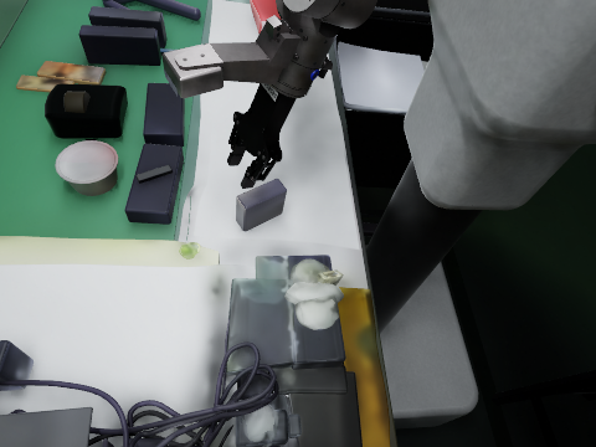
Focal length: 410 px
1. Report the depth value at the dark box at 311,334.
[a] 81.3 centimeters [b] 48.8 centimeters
b
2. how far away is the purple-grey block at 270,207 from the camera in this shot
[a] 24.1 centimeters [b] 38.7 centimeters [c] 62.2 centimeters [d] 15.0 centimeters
c
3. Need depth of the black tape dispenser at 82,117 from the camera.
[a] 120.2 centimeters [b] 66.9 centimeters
b
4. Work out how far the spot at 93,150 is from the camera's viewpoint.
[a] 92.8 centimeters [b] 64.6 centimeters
b
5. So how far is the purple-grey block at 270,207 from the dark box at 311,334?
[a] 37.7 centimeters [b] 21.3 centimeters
b
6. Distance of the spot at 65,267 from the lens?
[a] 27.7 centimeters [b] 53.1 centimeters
b
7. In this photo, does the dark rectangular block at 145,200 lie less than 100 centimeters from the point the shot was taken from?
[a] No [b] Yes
b
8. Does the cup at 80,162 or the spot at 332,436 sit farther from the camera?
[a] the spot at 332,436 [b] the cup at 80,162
b
